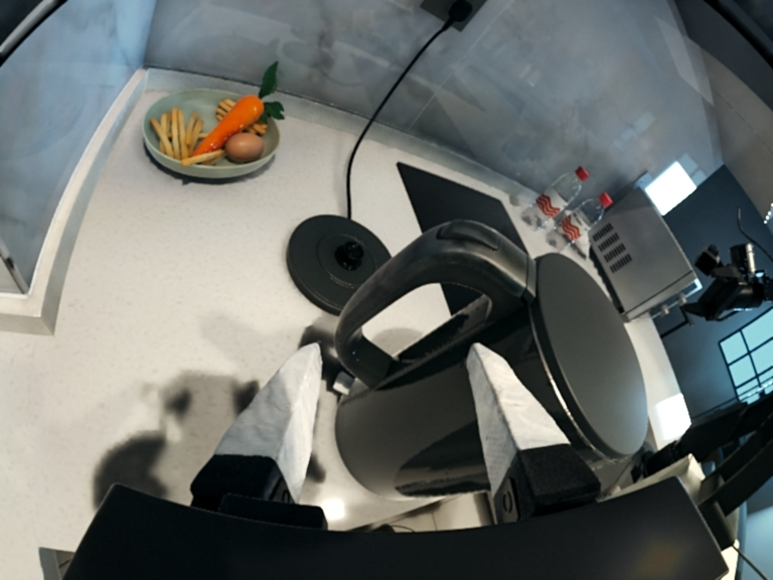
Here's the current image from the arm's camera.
What's the remaining forward stroke to the orange carrot at (235, 124)? Reply in plain English. -> Estimated 12.7 in.
I need to know which of the spot at (88, 240) and the spot at (586, 358) is closer to the gripper fingertips. Reply in plain English. -> That would be the spot at (586, 358).
How far must the end effector move forward until its tips are level with the spot at (550, 311)? Reply in plain English. -> About 1.1 in, forward only.
What lateral offset separates the orange carrot at (235, 124) from the gripper's fingertips? Reply in plain English. -> Maybe 7.8 in left.
Tell me whether the orange carrot at (235, 124) is above or below the gripper axis in the wrist view, and how far. Reply in plain English. -> 4.5 in up.
